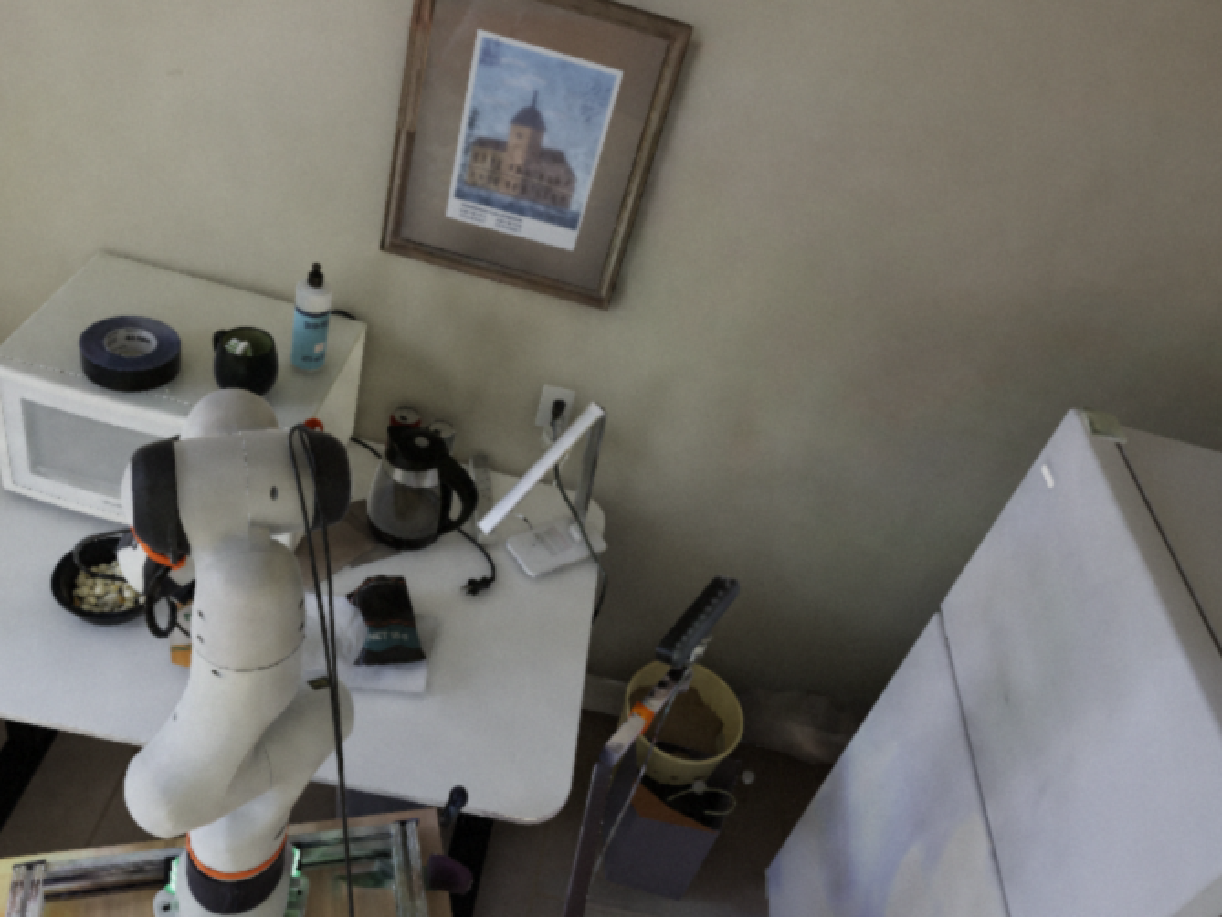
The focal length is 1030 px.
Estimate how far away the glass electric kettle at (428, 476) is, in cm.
206.9
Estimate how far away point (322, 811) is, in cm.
236.3
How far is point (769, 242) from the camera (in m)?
1.93
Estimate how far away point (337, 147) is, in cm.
186.0
